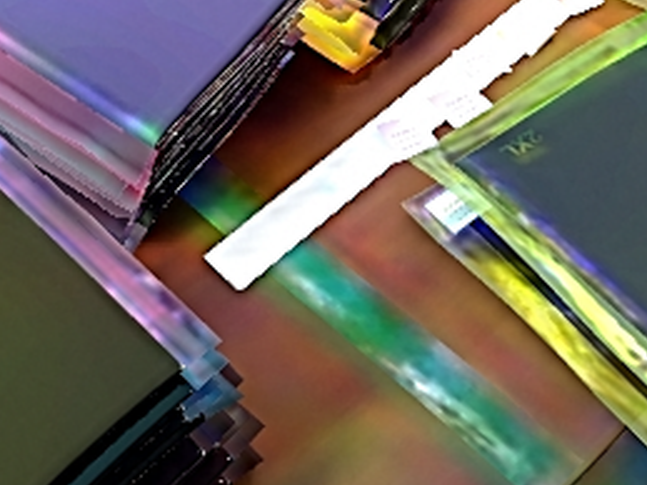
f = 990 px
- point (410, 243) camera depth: 0.880 meters
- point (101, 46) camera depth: 0.748 meters
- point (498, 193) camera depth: 0.842 meters
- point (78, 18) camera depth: 0.757 meters
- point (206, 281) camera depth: 0.846 meters
